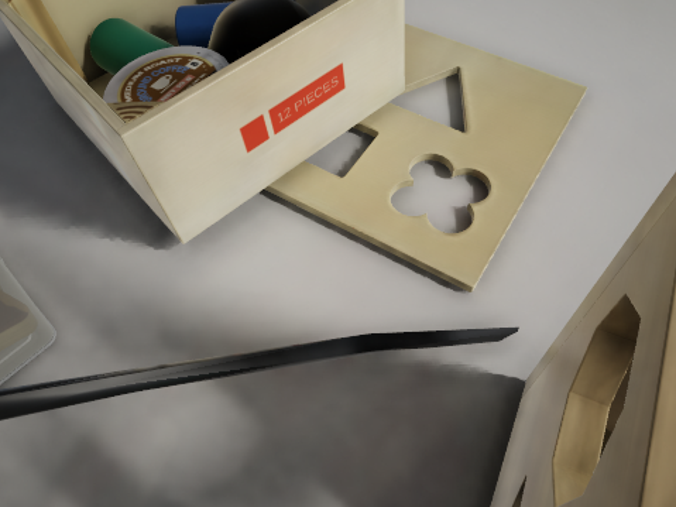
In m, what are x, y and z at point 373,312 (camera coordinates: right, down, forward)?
(0.014, 0.024, 0.220)

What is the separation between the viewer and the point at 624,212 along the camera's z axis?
238 mm

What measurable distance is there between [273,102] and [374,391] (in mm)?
118

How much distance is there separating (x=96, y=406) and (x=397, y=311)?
0.120m

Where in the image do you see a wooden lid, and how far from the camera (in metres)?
[501, 116], 0.264 metres

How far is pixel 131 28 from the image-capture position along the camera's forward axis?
0.894 feet

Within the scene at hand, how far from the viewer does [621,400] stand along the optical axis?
0.163m

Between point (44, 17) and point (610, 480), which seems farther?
point (44, 17)

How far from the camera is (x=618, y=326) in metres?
0.115

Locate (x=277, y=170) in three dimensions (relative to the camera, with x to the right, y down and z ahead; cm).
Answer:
(-2.7, -3.7, 24.3)

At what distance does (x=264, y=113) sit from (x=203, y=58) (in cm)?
3.7

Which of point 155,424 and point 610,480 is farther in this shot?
point 155,424

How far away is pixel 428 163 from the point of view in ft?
0.850

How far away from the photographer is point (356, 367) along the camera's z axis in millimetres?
208

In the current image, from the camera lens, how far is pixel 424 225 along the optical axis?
0.233 m

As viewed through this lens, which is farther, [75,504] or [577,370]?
[75,504]

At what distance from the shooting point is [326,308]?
0.222m

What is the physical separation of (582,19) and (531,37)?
0.113 feet
